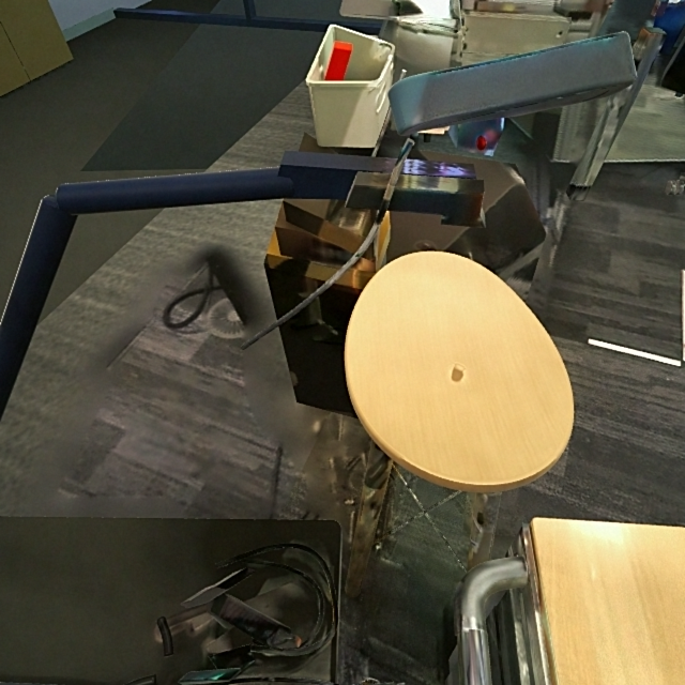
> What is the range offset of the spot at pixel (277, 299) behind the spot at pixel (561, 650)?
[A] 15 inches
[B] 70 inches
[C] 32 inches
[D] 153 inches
[C]
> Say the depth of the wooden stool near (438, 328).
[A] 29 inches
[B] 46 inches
[A]
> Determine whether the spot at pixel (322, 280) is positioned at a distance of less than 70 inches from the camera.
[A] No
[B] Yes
[B]
